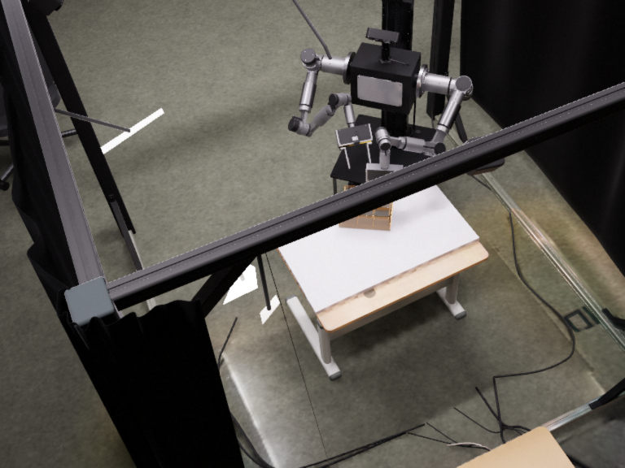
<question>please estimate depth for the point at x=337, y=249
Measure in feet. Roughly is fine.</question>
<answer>about 11 feet</answer>
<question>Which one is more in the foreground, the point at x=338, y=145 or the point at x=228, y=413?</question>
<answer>the point at x=228, y=413</answer>
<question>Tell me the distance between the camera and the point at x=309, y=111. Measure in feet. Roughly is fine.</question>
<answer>about 12 feet</answer>
